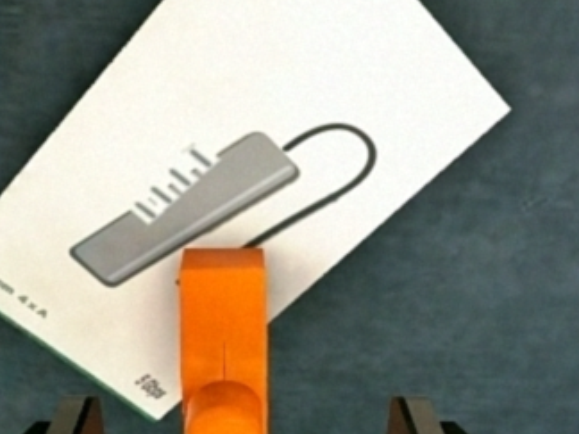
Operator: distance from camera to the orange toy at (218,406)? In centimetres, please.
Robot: Approximately 20.4 centimeters.
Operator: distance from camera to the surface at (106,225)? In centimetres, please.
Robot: Approximately 23.1 centimeters.
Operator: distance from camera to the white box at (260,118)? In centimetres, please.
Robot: Approximately 22.0 centimeters.
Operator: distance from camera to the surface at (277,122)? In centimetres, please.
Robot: Approximately 22.1 centimeters.
